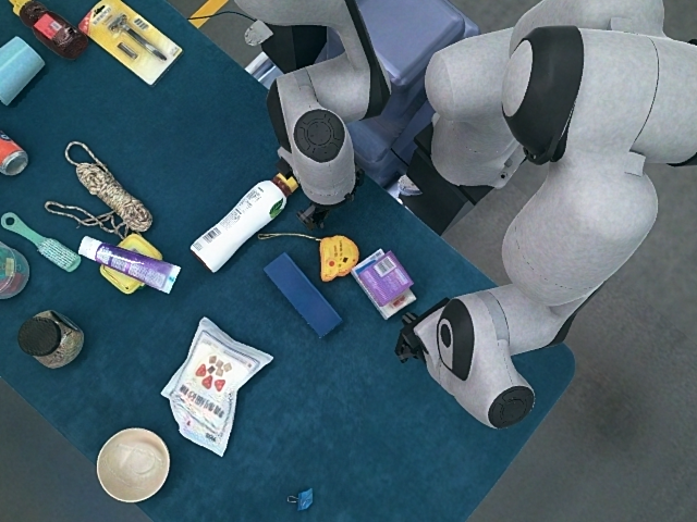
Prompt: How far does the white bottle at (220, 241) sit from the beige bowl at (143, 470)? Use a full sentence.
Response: The actual distance between the beige bowl at (143, 470) and the white bottle at (220, 241) is close to 41.5 centimeters.

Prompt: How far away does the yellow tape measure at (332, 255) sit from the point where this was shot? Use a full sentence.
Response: The distance from the camera to the yellow tape measure at (332, 255) is 116.9 centimeters.

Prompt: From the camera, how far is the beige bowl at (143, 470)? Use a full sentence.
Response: The distance from the camera to the beige bowl at (143, 470) is 113.1 centimeters.

